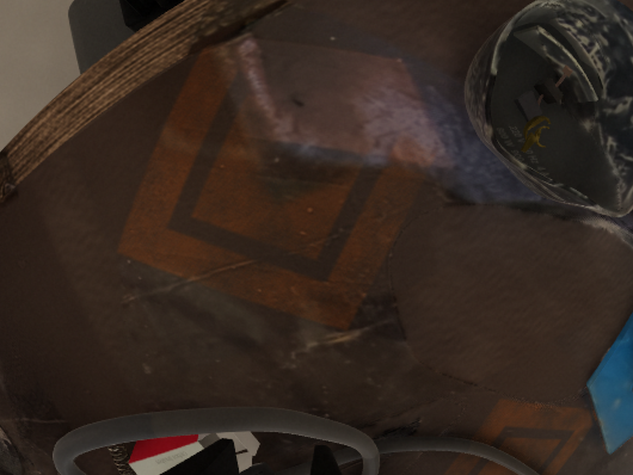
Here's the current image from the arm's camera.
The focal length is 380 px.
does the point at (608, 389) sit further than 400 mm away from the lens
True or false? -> False
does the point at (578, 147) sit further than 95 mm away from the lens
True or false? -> True
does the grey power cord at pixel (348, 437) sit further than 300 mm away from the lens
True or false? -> False
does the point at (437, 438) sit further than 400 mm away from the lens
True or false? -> False
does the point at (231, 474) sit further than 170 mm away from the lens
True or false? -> False
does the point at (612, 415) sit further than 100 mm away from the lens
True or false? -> True
